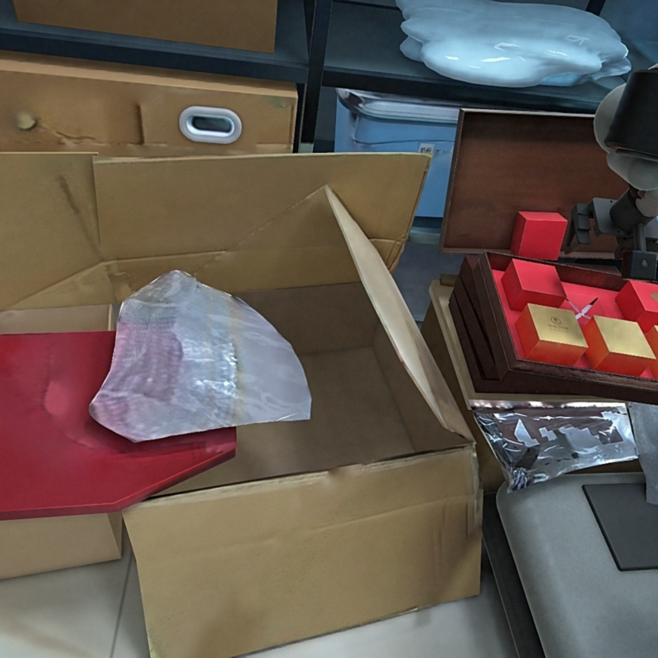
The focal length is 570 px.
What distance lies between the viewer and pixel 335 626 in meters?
0.96

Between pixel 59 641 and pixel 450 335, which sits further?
pixel 450 335

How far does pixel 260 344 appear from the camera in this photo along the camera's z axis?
0.97 meters

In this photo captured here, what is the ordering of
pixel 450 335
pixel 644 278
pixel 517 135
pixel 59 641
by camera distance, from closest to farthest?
pixel 644 278
pixel 59 641
pixel 517 135
pixel 450 335

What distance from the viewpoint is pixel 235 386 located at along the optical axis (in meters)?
0.90

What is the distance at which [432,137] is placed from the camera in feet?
3.58

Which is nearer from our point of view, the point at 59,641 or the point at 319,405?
the point at 59,641

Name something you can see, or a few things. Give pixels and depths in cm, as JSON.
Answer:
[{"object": "bubble wrap", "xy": [216, 342], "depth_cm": 94.8}, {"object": "brown container", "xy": [522, 375], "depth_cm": 86.3}, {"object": "bag", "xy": [567, 50], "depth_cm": 98.6}, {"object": "gold box", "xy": [559, 335], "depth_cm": 87.4}, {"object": "small red box", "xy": [539, 243], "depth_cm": 109.8}]

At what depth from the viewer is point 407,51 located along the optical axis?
1.05 meters

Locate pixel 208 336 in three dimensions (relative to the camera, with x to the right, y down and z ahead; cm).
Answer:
(-20.2, 1.2, 95.3)

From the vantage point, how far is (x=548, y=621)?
33.79 inches

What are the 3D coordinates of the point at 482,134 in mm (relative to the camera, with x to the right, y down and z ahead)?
(281, -356, 1041)

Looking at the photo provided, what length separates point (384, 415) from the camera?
4.201ft

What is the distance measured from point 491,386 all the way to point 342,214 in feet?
1.35

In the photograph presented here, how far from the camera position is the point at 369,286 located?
874mm

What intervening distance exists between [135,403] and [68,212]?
0.35 metres

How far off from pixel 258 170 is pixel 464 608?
33.47 inches

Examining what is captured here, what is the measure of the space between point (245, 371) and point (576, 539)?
1.992 ft
